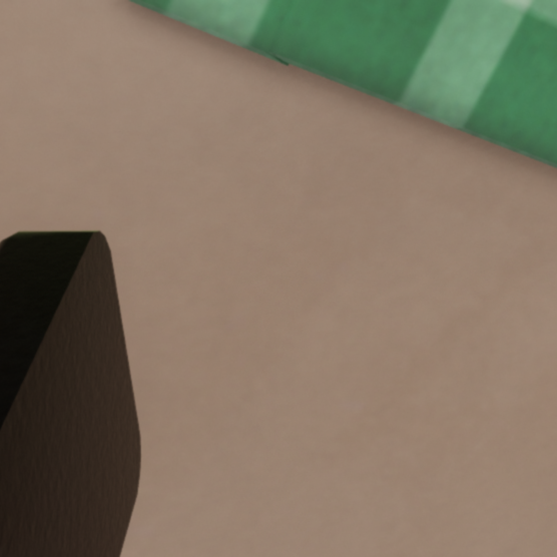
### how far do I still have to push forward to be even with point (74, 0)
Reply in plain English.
Around 9.5 centimeters to go.

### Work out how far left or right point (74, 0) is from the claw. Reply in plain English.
Looks like 5.3 centimeters left.

